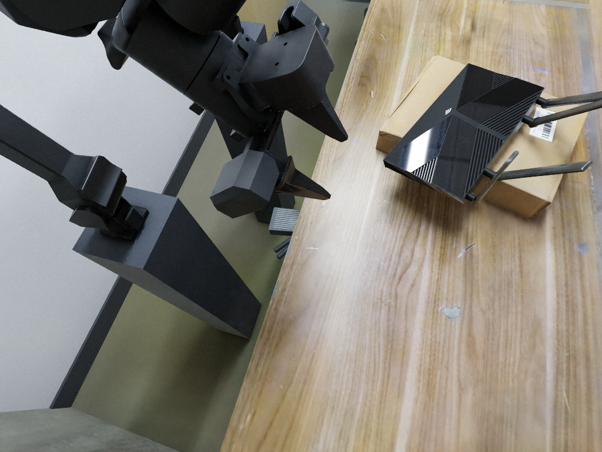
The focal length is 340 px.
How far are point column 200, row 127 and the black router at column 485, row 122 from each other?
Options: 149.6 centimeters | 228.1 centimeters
149.6 centimeters
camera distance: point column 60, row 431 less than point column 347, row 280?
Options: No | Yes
No
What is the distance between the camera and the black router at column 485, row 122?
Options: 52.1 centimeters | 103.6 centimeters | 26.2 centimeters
52.1 centimeters
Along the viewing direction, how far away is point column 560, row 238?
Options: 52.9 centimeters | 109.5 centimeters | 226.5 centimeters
52.9 centimeters
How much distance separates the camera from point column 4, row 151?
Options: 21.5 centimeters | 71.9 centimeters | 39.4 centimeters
39.4 centimeters
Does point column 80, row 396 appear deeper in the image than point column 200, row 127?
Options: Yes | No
No
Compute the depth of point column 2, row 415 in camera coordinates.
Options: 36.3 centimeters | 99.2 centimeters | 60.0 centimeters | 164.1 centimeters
99.2 centimeters
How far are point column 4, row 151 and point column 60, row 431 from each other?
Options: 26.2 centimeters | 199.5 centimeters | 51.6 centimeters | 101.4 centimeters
101.4 centimeters
